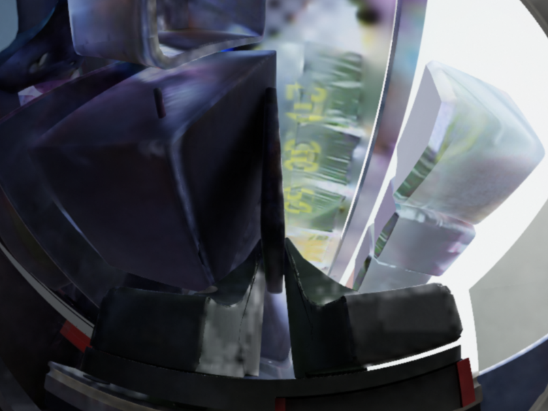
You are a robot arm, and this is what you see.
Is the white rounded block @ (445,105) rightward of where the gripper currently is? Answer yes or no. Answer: Yes.
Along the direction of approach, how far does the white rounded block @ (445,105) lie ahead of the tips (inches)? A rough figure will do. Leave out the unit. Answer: 3
